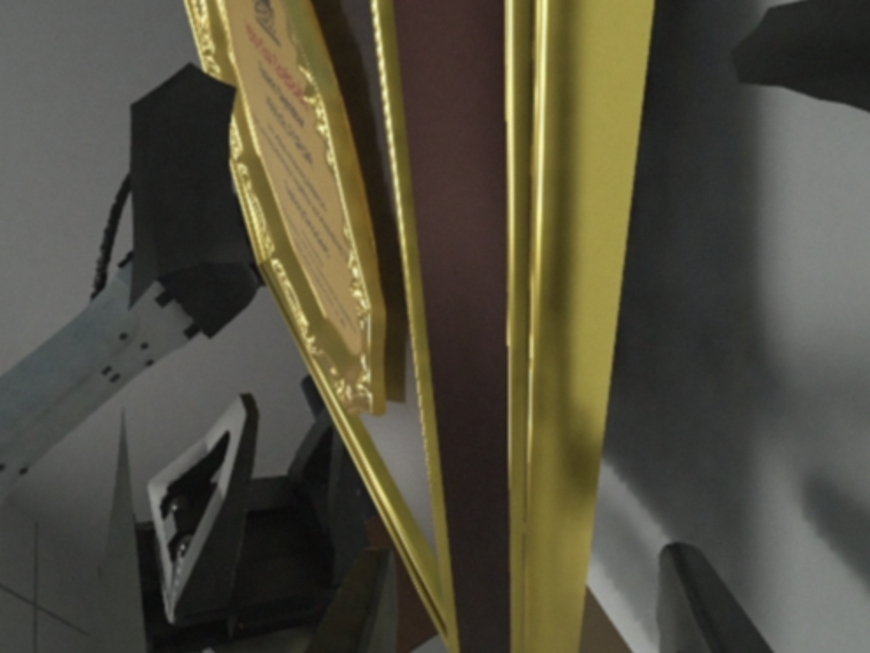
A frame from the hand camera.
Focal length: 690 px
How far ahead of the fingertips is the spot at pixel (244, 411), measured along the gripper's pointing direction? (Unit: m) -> 0.121 meters
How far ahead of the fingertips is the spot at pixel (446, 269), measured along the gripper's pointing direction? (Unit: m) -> 0.016 meters
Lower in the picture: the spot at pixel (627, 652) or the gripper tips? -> the spot at pixel (627, 652)
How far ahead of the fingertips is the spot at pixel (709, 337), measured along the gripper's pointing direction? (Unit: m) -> 0.023 meters
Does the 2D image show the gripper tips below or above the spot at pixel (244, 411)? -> below
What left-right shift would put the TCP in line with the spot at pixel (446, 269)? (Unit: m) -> left by 0.012 meters
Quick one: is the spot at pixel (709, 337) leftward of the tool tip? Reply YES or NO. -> NO
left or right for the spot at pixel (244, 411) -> left
